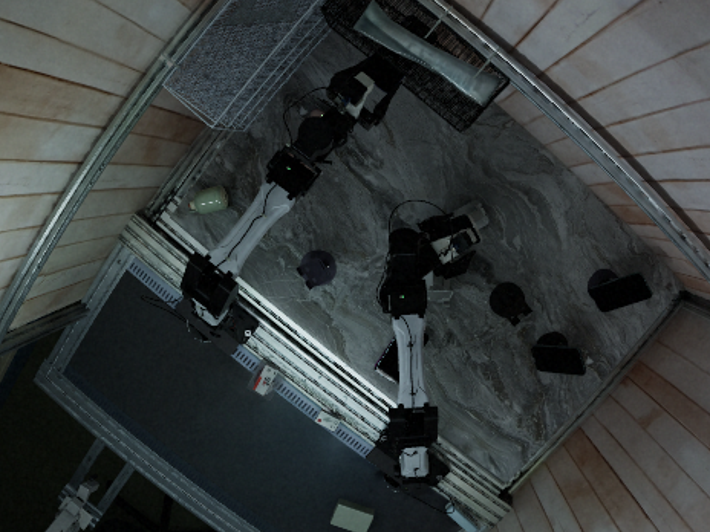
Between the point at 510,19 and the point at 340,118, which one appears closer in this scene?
the point at 510,19

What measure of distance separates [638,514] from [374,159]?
97.8 centimetres

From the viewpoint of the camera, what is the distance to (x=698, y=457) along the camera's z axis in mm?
998

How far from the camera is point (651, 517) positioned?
3.290ft

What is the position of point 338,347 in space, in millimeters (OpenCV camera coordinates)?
(-39, 198, 1416)

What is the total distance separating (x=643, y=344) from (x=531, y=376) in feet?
1.094

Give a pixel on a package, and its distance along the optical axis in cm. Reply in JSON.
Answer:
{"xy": [423, 54], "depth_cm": 95.8}

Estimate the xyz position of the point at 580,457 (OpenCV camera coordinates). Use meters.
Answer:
(0.570, 0.485, 1.363)

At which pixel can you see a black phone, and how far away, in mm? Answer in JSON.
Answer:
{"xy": [628, 292], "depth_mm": 1243}

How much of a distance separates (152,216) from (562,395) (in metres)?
1.142

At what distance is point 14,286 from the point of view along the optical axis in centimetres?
98.3

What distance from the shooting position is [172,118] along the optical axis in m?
1.197

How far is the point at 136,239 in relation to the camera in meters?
1.417

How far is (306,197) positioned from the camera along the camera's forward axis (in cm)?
136.9

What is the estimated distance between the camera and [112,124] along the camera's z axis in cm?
93.3

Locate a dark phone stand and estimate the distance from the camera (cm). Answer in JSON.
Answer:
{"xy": [504, 304], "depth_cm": 136.8}

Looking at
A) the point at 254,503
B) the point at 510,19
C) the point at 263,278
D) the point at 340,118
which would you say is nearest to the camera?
the point at 510,19

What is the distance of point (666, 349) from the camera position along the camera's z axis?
52.83 inches

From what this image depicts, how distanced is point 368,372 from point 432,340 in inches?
6.92
